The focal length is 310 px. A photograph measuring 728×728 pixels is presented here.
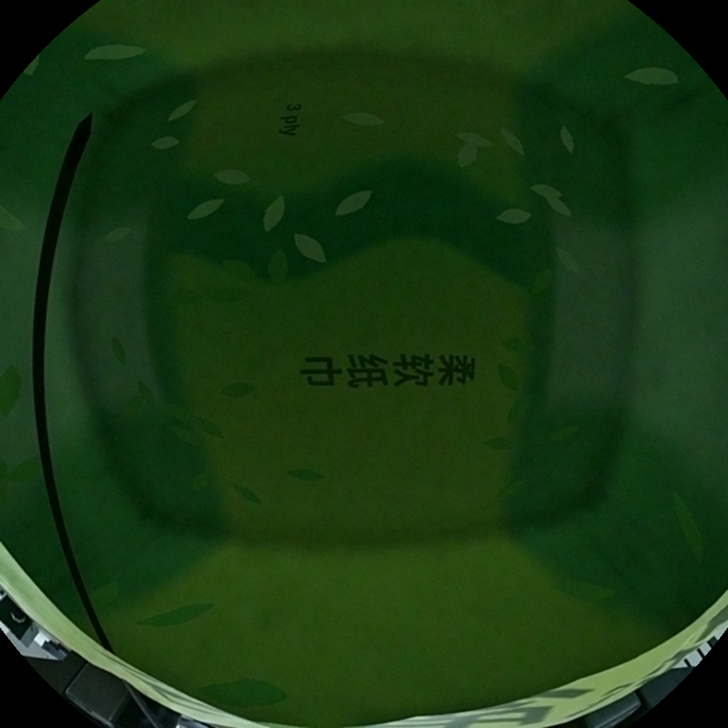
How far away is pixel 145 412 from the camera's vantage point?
0.202ft

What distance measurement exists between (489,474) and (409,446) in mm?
21

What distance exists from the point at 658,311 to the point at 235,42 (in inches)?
4.11

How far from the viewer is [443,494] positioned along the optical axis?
6.6cm

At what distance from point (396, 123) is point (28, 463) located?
0.327ft

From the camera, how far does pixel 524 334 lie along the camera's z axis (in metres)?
0.058

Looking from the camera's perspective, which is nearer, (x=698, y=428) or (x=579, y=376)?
(x=698, y=428)

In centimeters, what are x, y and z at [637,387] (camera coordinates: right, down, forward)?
(6.4, 0.5, 5.3)

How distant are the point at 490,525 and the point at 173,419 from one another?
81 millimetres

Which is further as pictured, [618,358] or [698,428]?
[618,358]

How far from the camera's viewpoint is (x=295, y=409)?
0.061 meters

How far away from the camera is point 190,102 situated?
45mm

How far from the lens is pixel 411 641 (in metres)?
0.037

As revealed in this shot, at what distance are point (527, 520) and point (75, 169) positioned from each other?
0.093m

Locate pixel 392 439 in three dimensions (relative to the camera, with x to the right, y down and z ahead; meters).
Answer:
(0.006, 0.016, 0.063)

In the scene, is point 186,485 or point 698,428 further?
point 186,485

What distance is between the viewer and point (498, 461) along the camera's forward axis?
0.064 m

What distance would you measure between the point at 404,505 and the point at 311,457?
0.024 m

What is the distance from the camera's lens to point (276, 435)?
6.2 cm

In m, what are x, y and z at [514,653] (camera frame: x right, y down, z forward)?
(0.025, 0.048, 0.031)

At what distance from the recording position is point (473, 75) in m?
0.043
